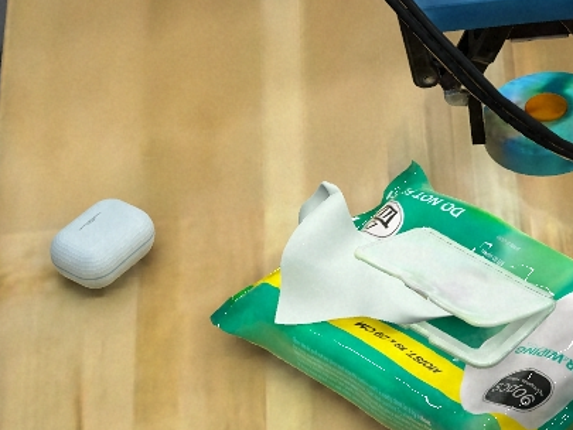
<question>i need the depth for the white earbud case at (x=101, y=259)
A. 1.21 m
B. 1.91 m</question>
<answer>B</answer>
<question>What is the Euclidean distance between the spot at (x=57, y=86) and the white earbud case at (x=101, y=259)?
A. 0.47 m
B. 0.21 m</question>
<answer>B</answer>
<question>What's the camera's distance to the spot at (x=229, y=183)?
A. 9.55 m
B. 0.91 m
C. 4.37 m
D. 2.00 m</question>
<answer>D</answer>
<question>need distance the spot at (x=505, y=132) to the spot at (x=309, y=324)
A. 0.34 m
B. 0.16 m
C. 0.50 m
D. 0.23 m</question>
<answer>D</answer>
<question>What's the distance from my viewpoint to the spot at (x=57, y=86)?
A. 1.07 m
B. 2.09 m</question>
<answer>B</answer>
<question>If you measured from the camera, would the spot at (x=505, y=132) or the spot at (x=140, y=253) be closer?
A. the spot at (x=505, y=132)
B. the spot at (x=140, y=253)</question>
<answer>A</answer>
